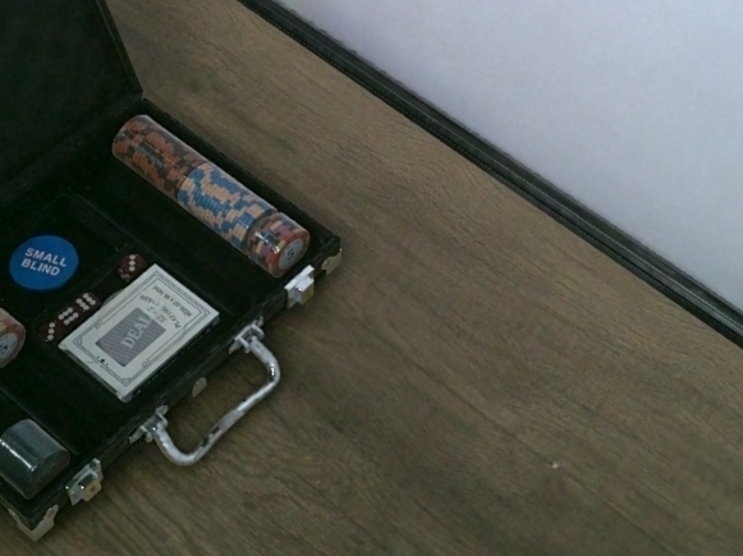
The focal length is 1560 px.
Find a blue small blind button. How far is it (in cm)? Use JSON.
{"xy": [33, 265], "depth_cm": 113.2}
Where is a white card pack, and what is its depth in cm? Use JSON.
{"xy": [115, 381], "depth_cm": 105.2}
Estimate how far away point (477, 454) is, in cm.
106.0
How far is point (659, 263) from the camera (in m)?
1.187
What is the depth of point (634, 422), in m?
1.082
